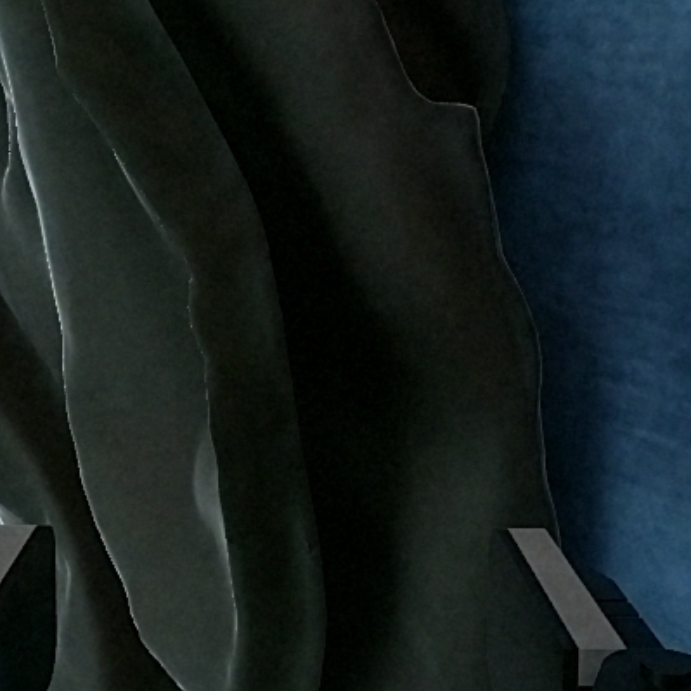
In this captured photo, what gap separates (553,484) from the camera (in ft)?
0.650

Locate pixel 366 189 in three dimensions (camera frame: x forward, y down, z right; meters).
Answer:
(0.167, -0.024, 0.003)

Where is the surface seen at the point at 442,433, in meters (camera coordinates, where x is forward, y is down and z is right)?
(0.177, 0.014, 0.015)

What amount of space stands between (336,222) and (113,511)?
0.235 feet

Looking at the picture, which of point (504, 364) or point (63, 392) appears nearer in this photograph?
point (504, 364)

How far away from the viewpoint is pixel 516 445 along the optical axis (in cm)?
17.4

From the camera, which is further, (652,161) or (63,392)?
(63,392)

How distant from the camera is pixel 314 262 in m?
0.180

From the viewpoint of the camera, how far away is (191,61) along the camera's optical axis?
17.7cm

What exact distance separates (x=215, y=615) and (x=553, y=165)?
9.6 cm

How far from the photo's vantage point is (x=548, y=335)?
0.195 meters

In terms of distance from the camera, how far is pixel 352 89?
0.165 metres

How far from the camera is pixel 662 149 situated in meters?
0.173

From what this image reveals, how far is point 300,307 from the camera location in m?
0.186

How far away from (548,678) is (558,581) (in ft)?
0.044

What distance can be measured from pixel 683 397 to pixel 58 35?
11.2cm

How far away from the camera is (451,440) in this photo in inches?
6.97

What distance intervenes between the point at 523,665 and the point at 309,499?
47mm

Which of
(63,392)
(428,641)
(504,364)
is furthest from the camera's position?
(63,392)

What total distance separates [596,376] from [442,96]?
0.057 metres

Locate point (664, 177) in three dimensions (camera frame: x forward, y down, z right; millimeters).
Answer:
(174, -27, 50)

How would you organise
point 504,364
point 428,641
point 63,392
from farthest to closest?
point 63,392 → point 428,641 → point 504,364
